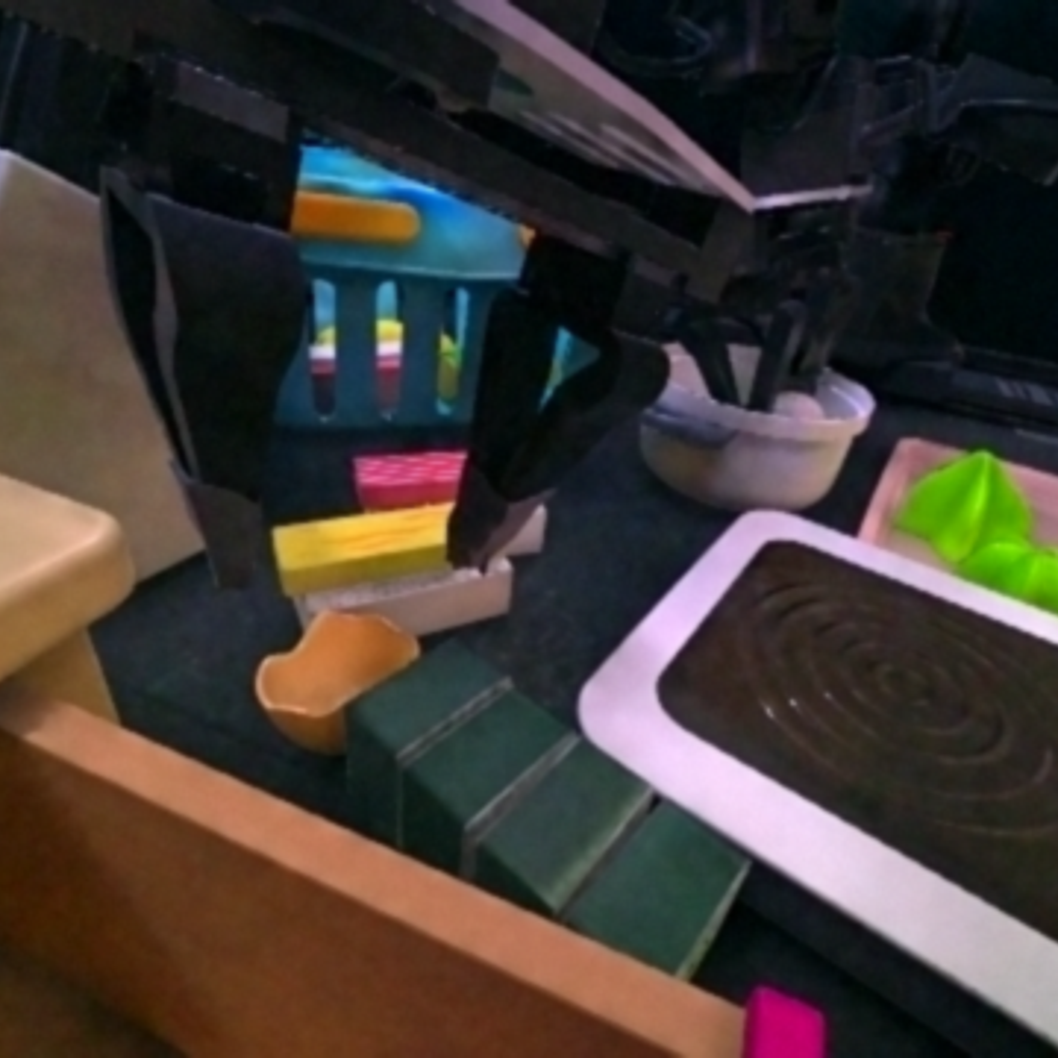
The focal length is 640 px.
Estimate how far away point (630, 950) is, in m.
0.11
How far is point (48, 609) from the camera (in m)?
0.07
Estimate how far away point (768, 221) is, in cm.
25.0
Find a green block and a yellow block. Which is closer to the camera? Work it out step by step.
Green block: pixel (439, 683), depth: about 15.8 cm
Yellow block: pixel (368, 553), depth: about 20.4 cm
Compare the depths: 15.8 < 20.4
Answer: green block
